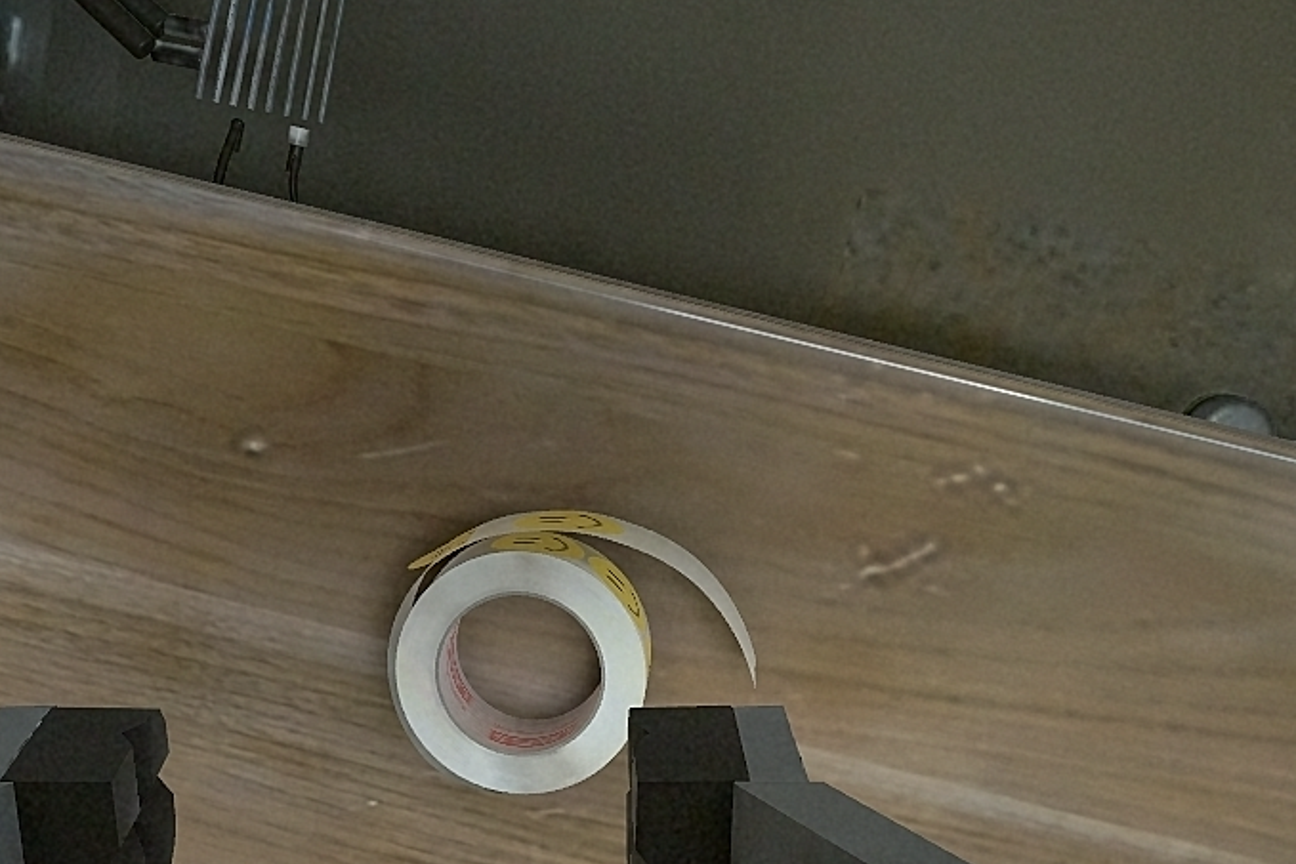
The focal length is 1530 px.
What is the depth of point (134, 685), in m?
0.436
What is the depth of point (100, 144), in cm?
128.3
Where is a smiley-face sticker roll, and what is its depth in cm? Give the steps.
Pixel: (459, 716)
Edges: (400, 723), (698, 560)
Apparent size = sqrt((698 - 400)^2 + (723 - 560)^2) = 340 px
True size: about 8.9 cm
Distance from the camera = focal length * true size / apparent size = 1530 * 8.9 / 340 = 40.0 cm
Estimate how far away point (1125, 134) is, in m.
1.198
